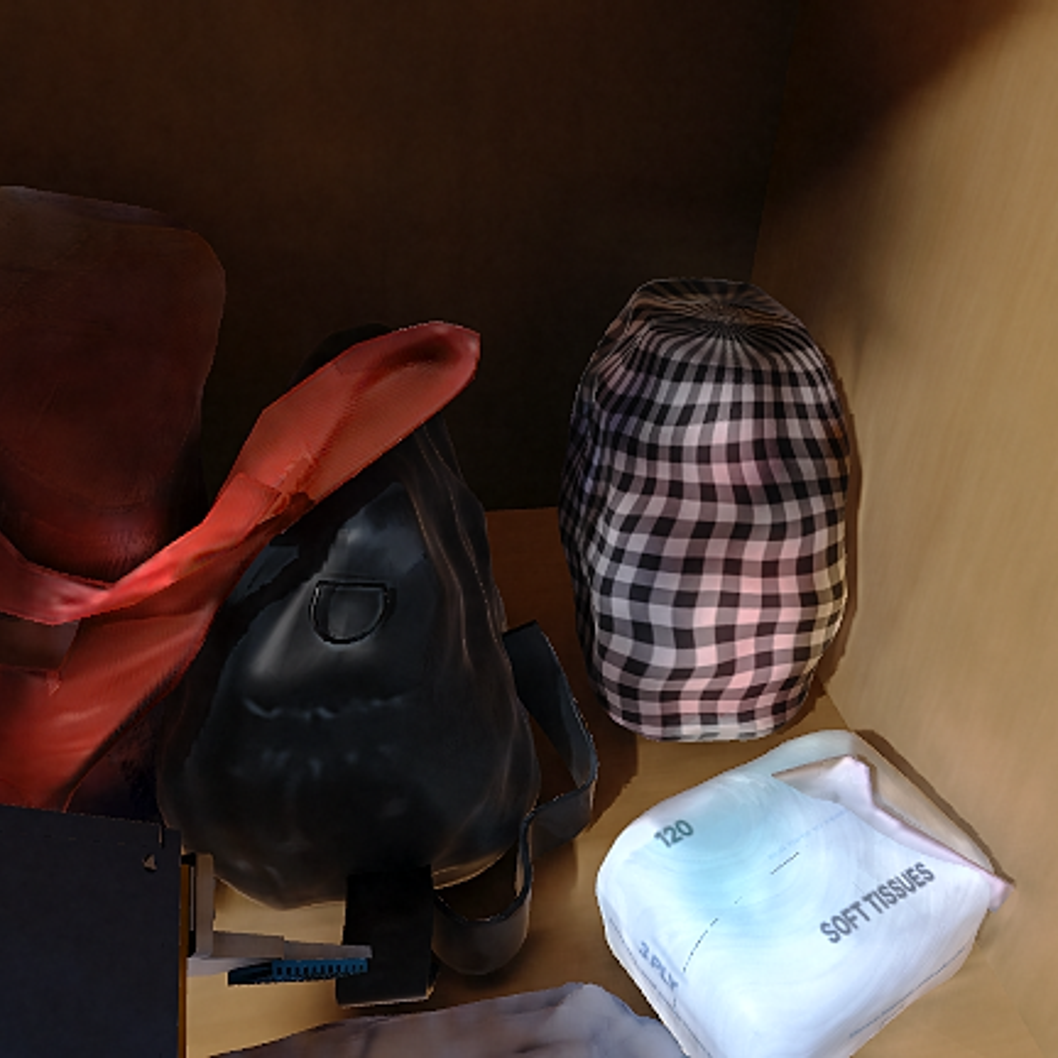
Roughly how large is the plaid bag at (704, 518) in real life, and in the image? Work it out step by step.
Actual size ≈ 24.2 cm
Edge pixels: (704, 279), (704, 739)
Apparent size = 739 - 279 = 460 px
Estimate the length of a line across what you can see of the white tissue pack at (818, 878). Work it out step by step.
Actual size ≈ 14.5 cm
Edge pixels: (654, 1007), (924, 796)
Apparent size = √((924 - 654)² + (1007 - 796)²) = 343 px
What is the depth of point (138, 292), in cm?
39.8
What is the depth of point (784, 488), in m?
0.482
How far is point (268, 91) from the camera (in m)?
0.532
